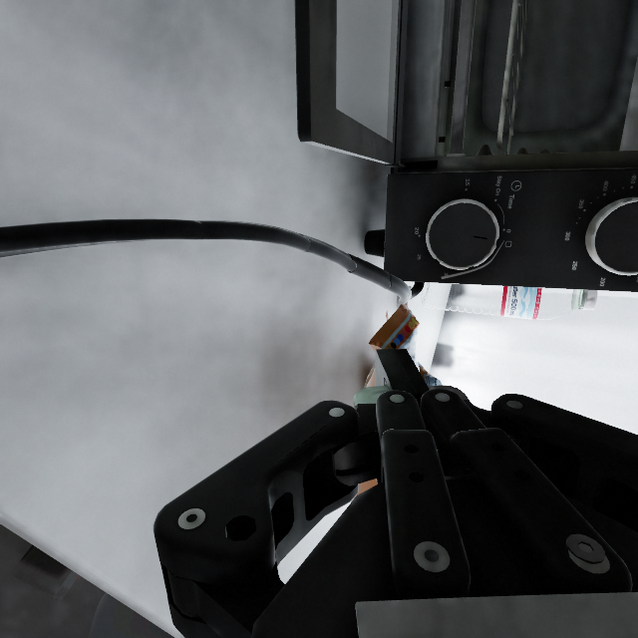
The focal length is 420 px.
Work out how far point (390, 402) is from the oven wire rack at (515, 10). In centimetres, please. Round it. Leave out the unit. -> 24
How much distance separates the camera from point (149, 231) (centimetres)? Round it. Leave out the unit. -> 7
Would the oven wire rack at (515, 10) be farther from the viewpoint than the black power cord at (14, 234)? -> yep
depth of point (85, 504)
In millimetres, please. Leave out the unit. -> 112
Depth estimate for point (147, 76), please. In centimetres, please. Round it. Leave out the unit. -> 11
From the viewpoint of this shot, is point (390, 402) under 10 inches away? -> yep
